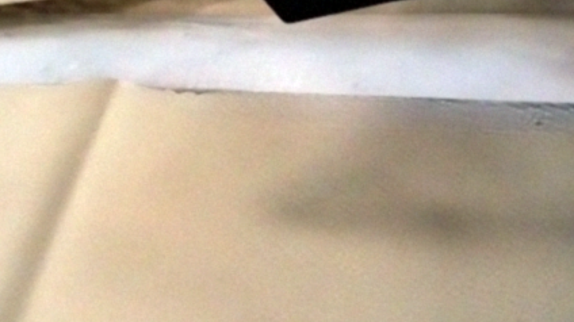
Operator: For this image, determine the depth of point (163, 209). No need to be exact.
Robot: Roughly 17 inches.
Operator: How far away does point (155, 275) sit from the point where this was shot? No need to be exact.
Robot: Roughly 16 inches.
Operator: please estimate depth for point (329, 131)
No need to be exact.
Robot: Roughly 18 inches.
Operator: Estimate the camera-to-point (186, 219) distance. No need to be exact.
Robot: Roughly 17 inches.
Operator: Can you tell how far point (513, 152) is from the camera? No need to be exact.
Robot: Roughly 17 inches.
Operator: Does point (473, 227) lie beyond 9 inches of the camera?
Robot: Yes.
